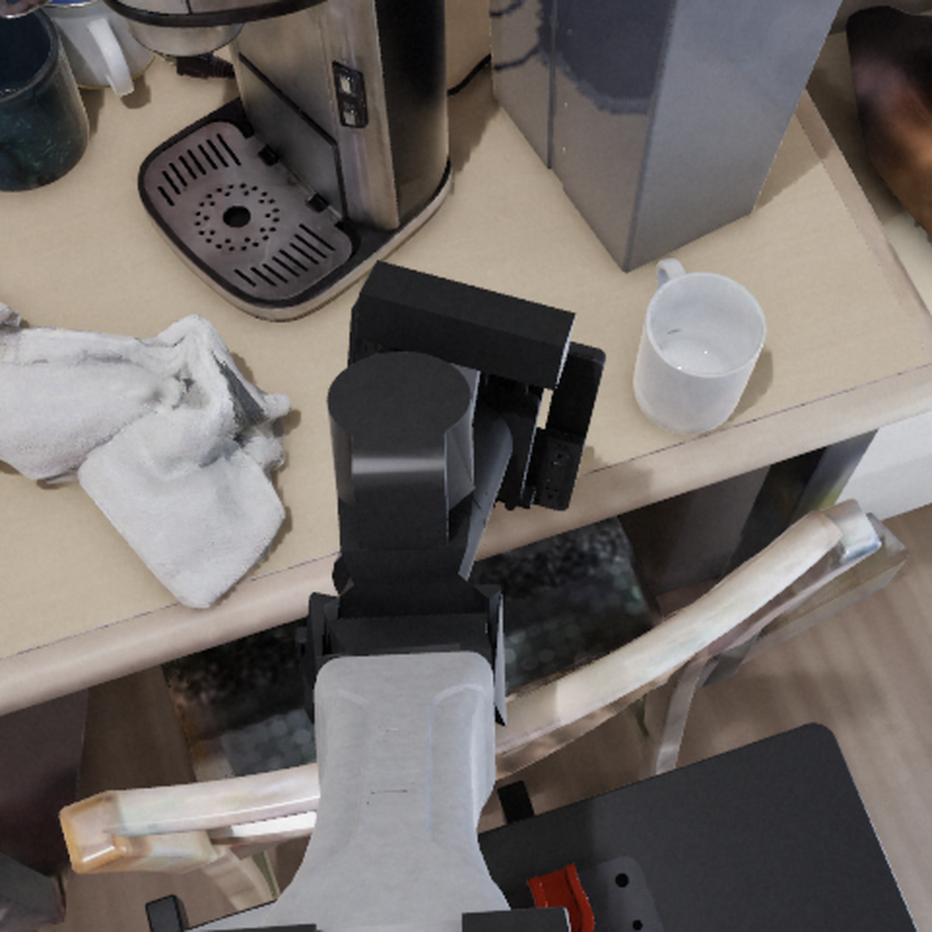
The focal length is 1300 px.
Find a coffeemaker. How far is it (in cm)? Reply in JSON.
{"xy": [350, 47], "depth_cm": 74.1}
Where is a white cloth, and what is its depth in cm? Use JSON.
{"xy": [131, 408], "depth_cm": 79.5}
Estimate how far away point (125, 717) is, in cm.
153.0
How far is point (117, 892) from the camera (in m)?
1.447
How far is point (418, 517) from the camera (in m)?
0.510
